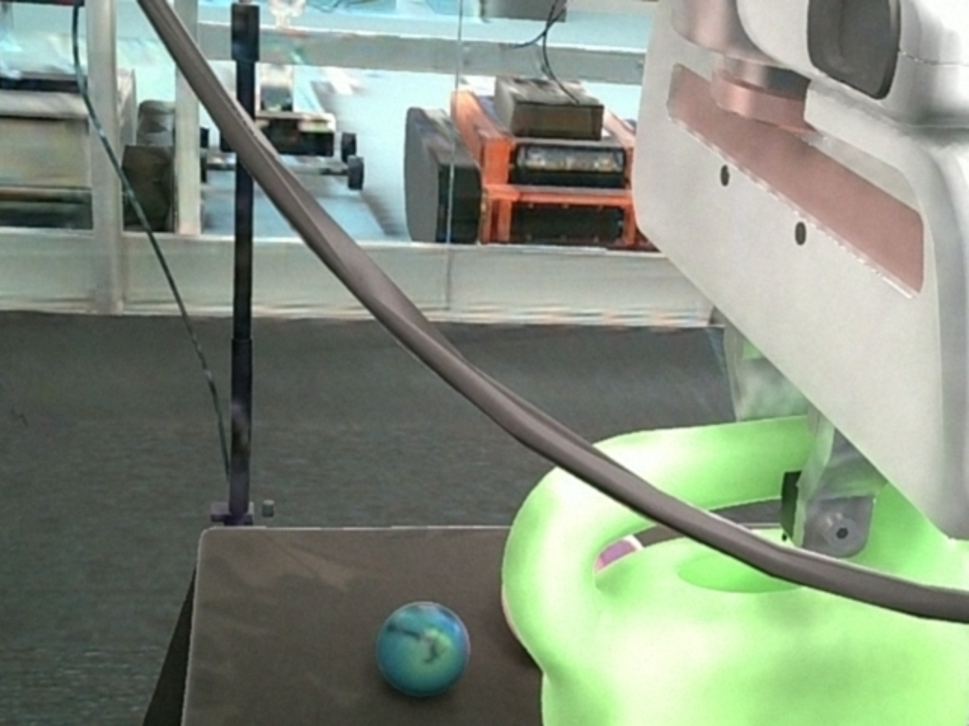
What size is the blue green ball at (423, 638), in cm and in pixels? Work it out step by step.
Physical size ≈ 6.2 cm
Endpoints: (423, 601), (423, 695)
Size in the image = 695 − 601 = 94 px
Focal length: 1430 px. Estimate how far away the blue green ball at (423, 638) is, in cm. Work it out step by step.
Distance = focal length × physical size ÷ size in the image = 1430 × 6.2 ÷ 94 = 94.3 cm
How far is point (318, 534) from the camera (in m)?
1.167
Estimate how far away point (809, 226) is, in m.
0.304
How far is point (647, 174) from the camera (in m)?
0.403
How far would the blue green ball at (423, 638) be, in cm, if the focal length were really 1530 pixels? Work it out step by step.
Distance = focal length × physical size ÷ size in the image = 1530 × 6.2 ÷ 94 = 100.9 cm
